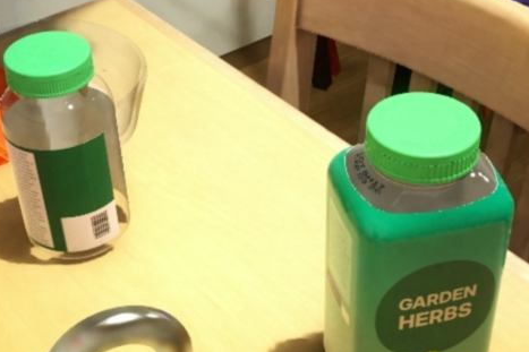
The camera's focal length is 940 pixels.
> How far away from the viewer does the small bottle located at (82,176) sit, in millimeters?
644 millimeters, roughly.
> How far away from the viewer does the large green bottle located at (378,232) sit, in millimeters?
472 millimeters, roughly.
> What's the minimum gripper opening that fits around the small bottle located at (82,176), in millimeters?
Looks like 78 millimeters.
